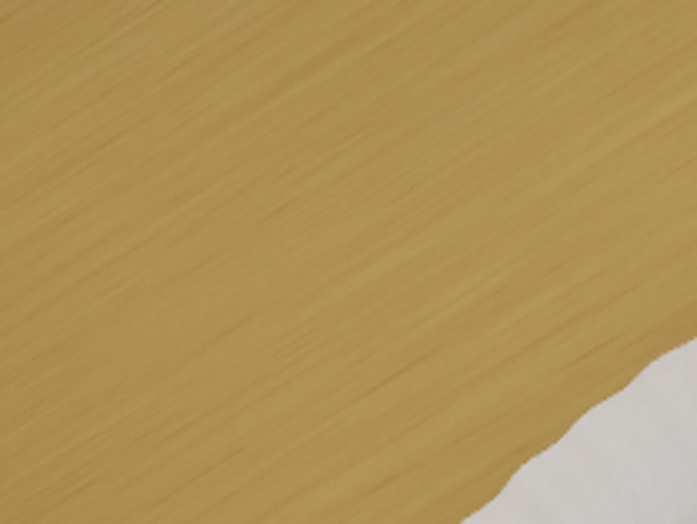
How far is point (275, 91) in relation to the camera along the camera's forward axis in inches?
25.65

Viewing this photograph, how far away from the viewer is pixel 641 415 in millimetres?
520

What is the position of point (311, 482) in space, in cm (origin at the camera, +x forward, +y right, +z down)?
(58.1, -0.5, 2.9)

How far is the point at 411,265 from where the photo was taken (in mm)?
600

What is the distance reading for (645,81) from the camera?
59.5 cm

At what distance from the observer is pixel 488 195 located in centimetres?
60.0

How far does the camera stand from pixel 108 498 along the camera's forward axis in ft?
1.993

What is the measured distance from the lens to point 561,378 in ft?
1.845

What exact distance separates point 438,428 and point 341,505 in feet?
0.052

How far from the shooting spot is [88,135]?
2.219 feet

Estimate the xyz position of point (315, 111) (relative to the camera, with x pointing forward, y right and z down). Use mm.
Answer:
(641, -5, -21)

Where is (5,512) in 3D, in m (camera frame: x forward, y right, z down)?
(0.621, -0.047, 0.035)

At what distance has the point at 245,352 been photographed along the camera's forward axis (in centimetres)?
61.1
